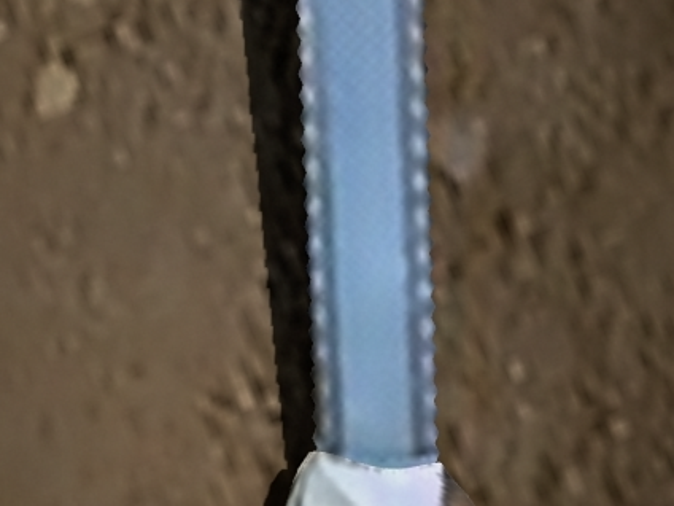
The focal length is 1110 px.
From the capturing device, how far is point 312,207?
0.207m

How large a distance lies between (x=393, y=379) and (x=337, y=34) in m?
0.065

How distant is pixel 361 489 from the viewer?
204 millimetres

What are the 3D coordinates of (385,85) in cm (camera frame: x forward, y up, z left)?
(20.7, 3.1, -0.9)

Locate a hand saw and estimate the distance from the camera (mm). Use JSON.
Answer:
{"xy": [369, 110], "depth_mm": 207}

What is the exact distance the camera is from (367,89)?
206 mm

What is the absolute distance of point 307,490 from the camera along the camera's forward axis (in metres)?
0.206

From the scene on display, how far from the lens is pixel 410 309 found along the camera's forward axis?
21.0 centimetres

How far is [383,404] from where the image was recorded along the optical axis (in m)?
0.211

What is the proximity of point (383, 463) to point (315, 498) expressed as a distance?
0.015 m

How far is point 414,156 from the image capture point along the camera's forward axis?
0.682 feet

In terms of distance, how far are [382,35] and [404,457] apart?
7.9 cm

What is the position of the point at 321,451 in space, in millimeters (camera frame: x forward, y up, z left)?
(210, -38, 3)

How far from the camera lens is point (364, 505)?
8.02 inches

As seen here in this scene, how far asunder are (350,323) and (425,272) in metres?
0.017
